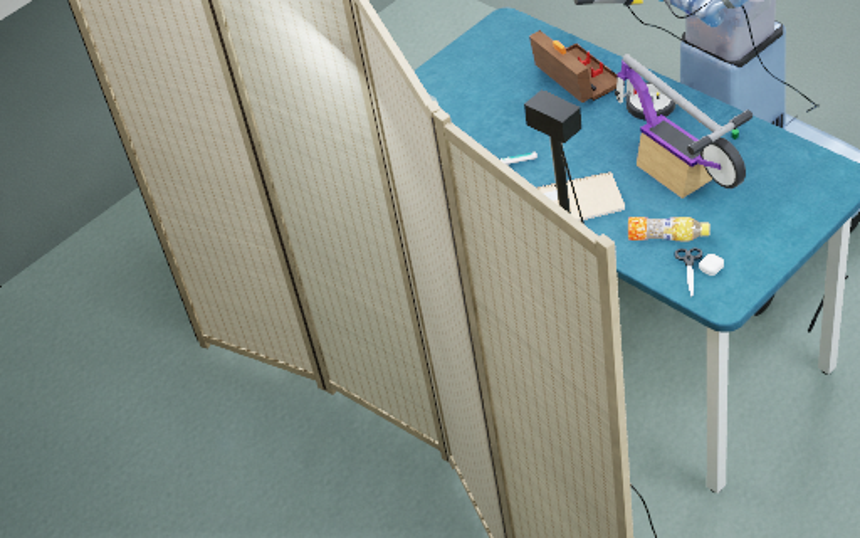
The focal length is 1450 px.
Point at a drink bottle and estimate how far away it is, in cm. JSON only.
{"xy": [647, 229], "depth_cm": 371.7}
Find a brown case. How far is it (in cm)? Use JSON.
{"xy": [582, 81], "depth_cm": 409.7}
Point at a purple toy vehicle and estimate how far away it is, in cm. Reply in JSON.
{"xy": [696, 163], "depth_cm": 376.7}
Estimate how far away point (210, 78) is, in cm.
376.0
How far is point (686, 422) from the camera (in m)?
4.326
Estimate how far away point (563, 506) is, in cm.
330.1
